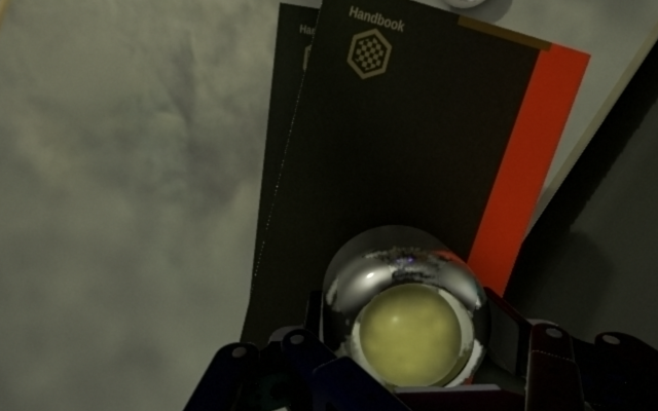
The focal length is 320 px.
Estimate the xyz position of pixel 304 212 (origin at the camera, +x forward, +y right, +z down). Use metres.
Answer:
(0.196, -0.014, 0.004)

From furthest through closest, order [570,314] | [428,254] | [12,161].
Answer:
[570,314] > [12,161] > [428,254]

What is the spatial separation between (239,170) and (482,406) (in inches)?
11.25

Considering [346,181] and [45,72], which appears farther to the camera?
[45,72]

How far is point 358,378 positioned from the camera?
85 millimetres

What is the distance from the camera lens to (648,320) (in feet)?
1.25

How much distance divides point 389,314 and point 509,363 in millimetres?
52

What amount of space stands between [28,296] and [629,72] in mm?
648

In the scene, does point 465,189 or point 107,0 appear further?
point 107,0

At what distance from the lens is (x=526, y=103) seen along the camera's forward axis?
0.604 feet

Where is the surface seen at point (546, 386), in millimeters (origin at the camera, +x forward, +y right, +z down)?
(79, 55, 45)

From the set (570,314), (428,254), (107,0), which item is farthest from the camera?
(570,314)

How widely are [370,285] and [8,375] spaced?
18.07 inches

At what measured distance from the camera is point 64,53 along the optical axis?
1.002 feet

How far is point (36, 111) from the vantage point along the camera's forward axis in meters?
0.31

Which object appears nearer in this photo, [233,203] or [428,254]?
[428,254]

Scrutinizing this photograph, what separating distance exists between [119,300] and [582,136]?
504 millimetres

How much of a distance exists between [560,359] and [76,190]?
15.72 inches

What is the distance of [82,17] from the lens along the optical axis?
11.80 inches

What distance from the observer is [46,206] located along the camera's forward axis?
33.0cm

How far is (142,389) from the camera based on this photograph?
0.36 m

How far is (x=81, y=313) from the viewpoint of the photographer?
35.0 cm

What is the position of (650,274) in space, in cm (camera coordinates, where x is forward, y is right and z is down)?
(36.9, 38.1, 8.2)
